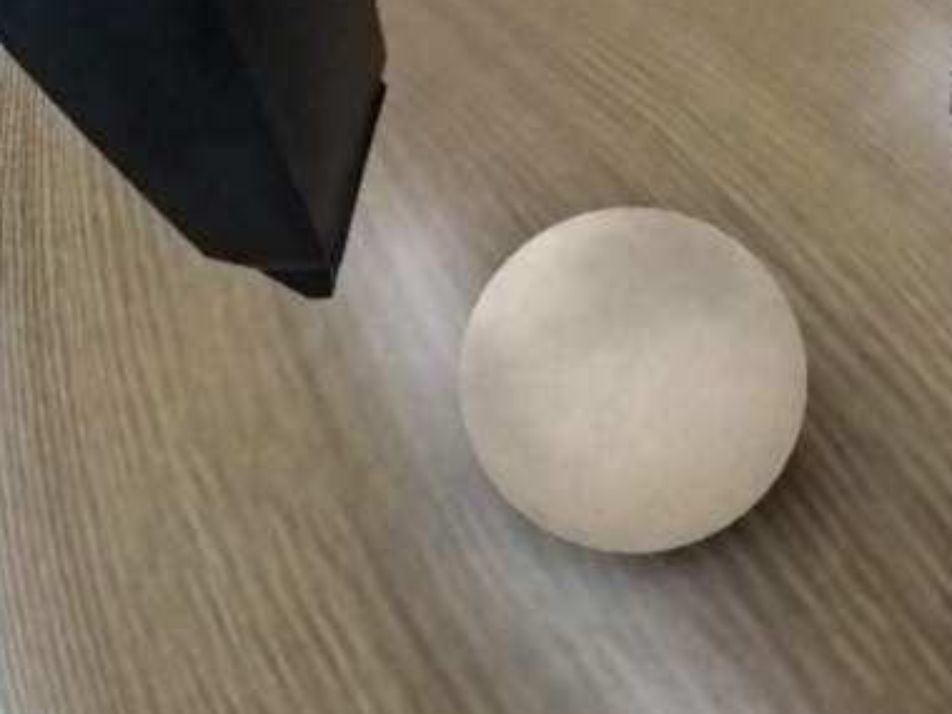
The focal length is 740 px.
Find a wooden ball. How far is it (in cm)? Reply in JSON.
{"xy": [682, 397], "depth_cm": 6.9}
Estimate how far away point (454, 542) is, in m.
0.100
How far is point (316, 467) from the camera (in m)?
0.107
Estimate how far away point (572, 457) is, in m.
0.071
